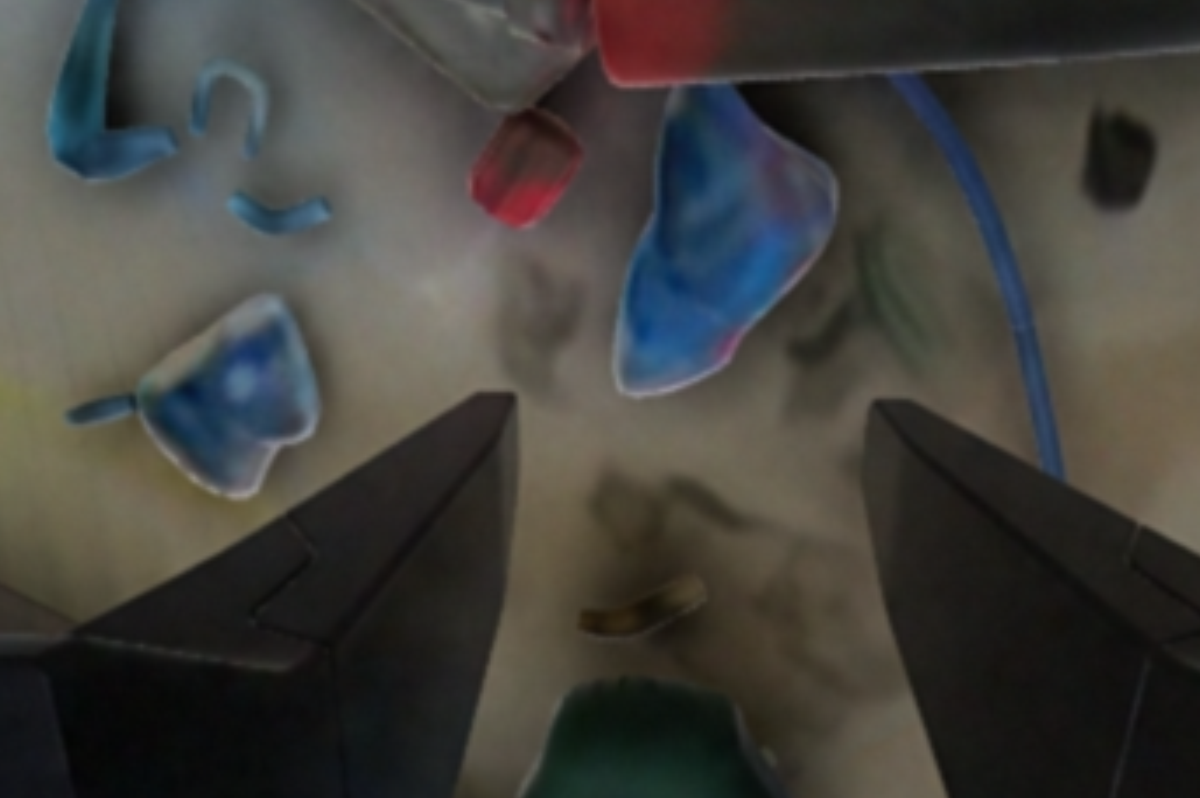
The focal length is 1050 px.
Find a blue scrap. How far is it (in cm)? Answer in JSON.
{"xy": [687, 320], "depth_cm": 12.9}
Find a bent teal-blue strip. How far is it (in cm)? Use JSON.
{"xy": [71, 106], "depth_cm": 12.5}
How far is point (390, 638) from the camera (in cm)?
6.7
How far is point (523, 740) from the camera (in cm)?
15.8
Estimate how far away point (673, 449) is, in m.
0.146
